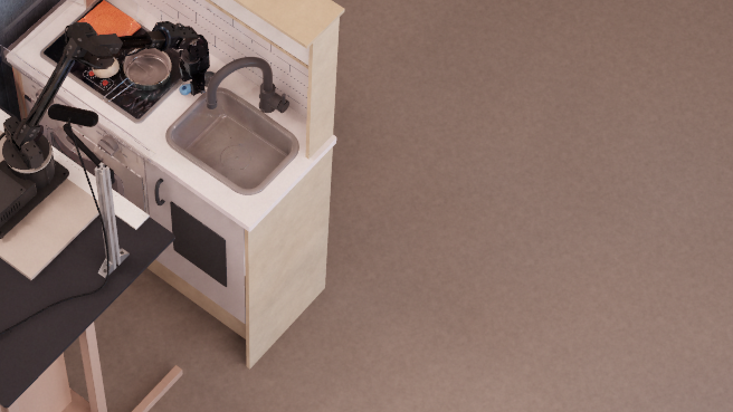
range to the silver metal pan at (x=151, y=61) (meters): 4.2
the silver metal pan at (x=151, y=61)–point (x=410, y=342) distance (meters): 0.9
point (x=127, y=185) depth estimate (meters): 4.2
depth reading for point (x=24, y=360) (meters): 3.8
